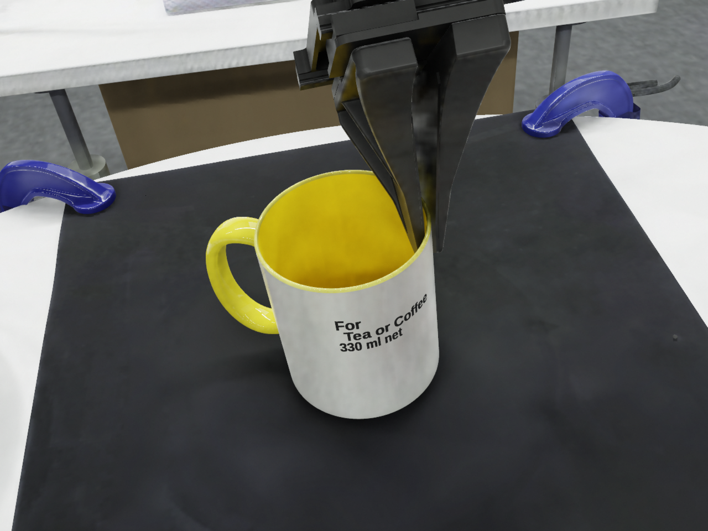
Prompt: Need depth of the blue clamp seen at 558,104 from the camera.
Response: Depth: 56.0 cm.

Prompt: How far away from the viewer does the spot at 324,487 sit?
Response: 37.5 cm, roughly.

Prompt: Taking the spot at 185,371 as the closer one, how much farther is the spot at 79,256?
Response: by 7.7 cm

